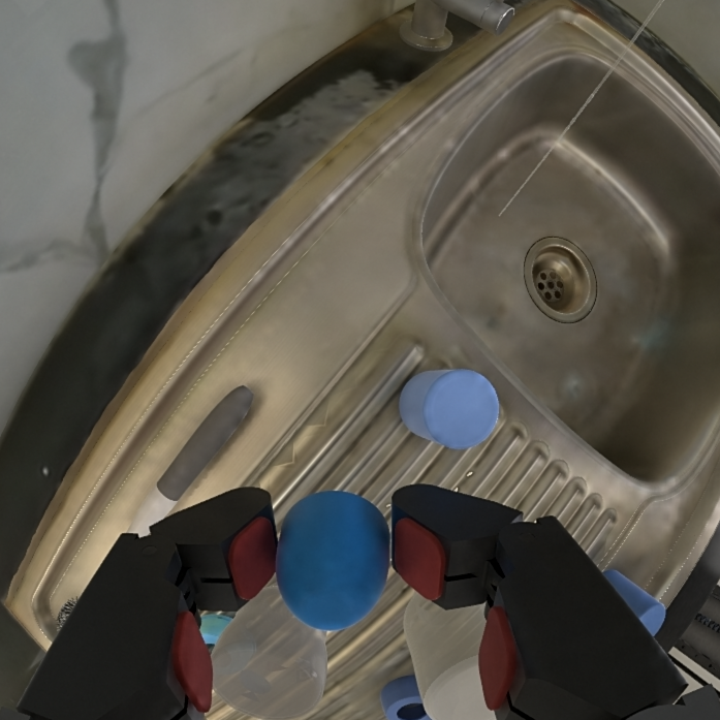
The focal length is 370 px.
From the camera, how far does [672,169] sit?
0.326 metres

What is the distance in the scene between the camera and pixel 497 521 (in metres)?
0.131

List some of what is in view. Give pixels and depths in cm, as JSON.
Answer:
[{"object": "metallic tap", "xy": [426, 27], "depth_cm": 21.6}, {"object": "light blue cup", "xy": [456, 416], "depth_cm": 16.4}, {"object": "bottle brush", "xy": [241, 402], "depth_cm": 20.9}]

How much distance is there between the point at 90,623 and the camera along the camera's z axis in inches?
2.72

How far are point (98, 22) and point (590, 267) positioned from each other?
1.795 ft

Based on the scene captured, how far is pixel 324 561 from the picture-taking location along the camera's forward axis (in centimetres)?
11.9

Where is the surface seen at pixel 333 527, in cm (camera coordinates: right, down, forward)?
(-1.0, 6.5, 13.5)

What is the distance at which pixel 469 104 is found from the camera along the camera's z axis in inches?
9.88

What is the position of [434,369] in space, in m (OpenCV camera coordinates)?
(0.046, 0.006, 0.231)

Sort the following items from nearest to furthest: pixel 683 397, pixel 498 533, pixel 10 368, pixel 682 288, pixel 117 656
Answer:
pixel 117 656
pixel 498 533
pixel 10 368
pixel 683 397
pixel 682 288

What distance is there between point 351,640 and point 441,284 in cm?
36.1

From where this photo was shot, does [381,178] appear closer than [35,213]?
No

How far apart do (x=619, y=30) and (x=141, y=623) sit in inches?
25.47

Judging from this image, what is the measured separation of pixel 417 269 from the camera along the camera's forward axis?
23.8 centimetres

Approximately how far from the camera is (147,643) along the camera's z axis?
0.068m

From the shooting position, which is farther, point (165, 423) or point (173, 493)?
point (165, 423)

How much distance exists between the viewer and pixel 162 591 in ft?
0.296

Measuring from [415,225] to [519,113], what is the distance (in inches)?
10.34
